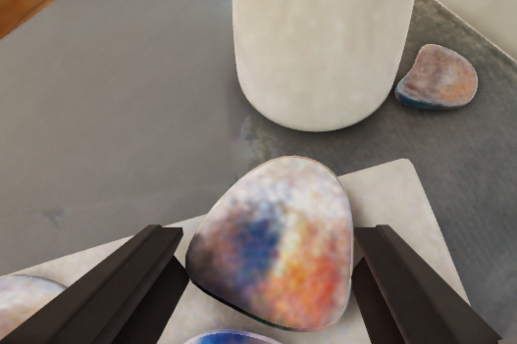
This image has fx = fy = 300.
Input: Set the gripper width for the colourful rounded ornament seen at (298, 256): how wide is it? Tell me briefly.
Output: Looks like 5.6 cm.
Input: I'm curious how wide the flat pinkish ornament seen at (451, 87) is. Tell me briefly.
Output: The flat pinkish ornament seen at (451, 87): about 5.3 cm.
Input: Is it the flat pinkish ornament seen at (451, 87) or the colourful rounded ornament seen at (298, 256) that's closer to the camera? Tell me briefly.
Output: Should be the colourful rounded ornament.
